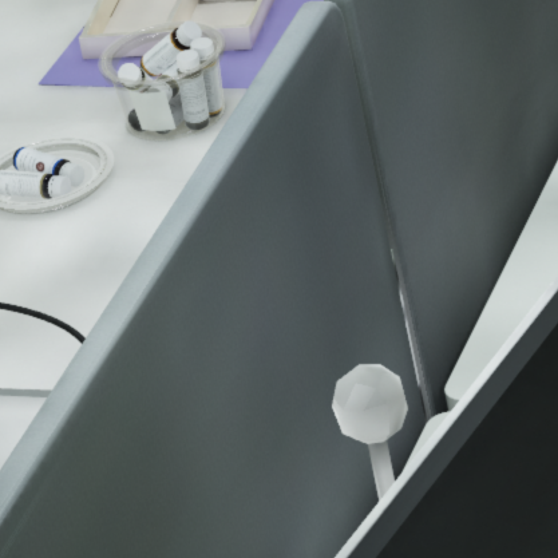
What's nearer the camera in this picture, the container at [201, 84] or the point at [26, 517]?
point at [26, 517]
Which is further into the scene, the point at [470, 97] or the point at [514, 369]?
point at [470, 97]
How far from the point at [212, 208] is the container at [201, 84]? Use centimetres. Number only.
90
